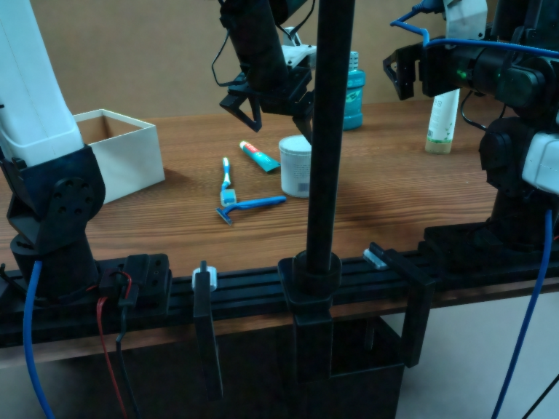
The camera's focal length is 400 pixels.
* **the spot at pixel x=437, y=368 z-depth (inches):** 48
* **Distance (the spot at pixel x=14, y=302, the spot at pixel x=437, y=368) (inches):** 47
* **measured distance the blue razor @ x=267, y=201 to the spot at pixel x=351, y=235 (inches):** 6
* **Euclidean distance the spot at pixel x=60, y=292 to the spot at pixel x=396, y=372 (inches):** 24
